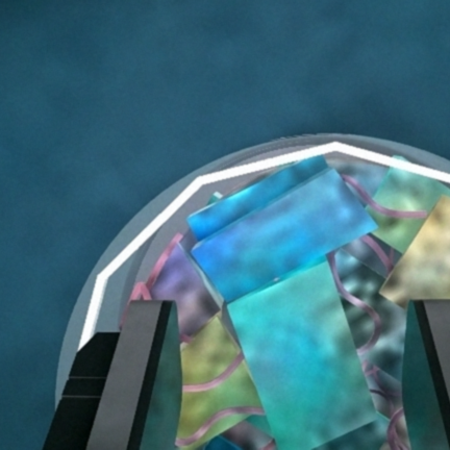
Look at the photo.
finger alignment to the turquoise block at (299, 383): 0.001 m right, 0.015 m down.
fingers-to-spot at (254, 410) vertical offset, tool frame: 0.021 m down.
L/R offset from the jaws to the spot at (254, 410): 0.007 m left.
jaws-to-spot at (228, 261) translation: 0.011 m left, 0.004 m up, 0.025 m forward.
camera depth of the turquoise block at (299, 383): 0.158 m.
